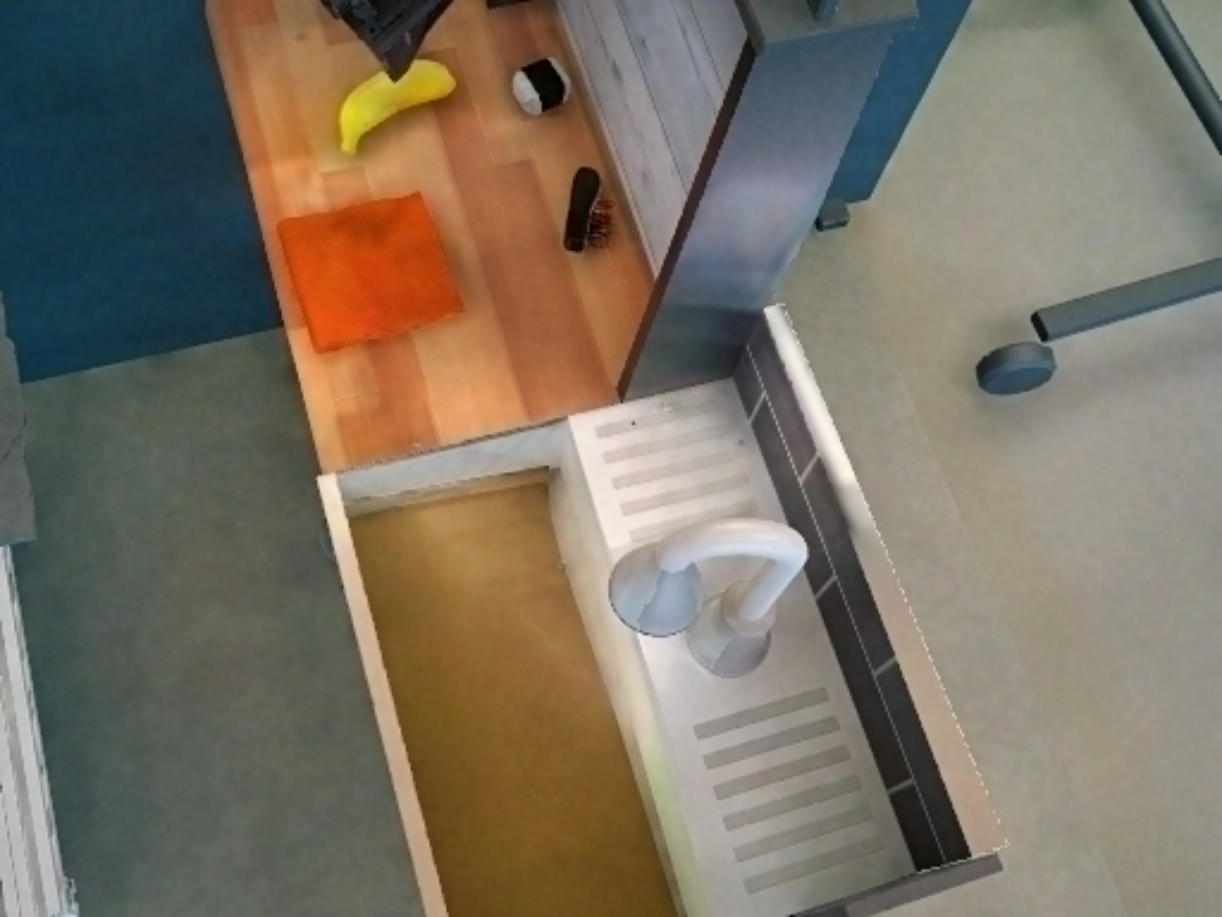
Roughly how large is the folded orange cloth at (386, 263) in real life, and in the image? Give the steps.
Actual span ≈ 10.6 cm
Endpoints: (296, 290), (443, 246)
Span in pixels = sqrt((443 - 296)^2 + (290 - 246)^2) = 153 px
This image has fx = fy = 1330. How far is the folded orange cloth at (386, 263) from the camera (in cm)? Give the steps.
Distance from the camera = focal length * actual span / span in pixels = 1330 * 10.6 / 153 = 92.1 cm
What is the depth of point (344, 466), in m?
0.875
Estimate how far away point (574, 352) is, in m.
0.924
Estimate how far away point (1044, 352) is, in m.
1.515
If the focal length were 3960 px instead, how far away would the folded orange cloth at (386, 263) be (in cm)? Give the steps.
Distance from the camera = focal length * actual span / span in pixels = 3960 * 10.6 / 153 = 274.4 cm
